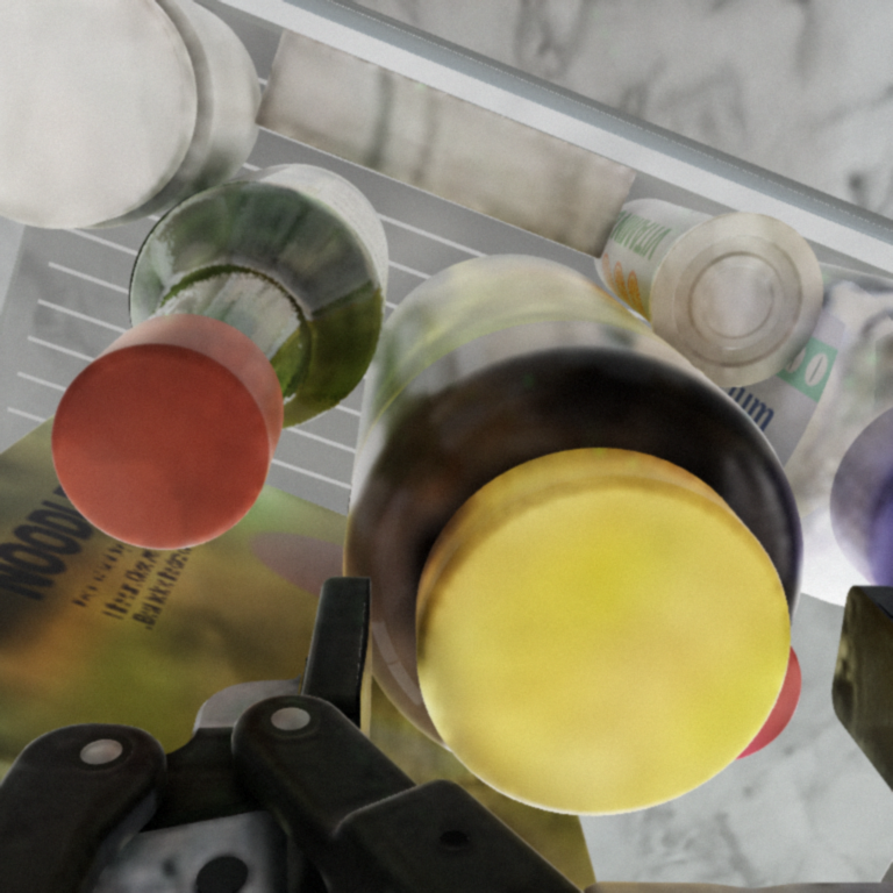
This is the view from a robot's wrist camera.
The move that takes the tool tip to the point at [207, 629], in its own frame, is 0.070m to the left, 0.025m down and 0.048m forward.
The forward offset of the point at [188, 66] from the gripper's fingertips along the tool axis is 0.057m.
To aim the arm at the point at [188, 66], jog it 0.068m to the left and 0.084m up.
In the gripper's forward direction, the gap from the tips to the point at [572, 868] measures 0.006m.
The lateral shift required before the jaws line up with the point at [572, 868] is 0.001m to the left.
For the fingers to point right at the point at [572, 868], the wrist-cam view says move down.
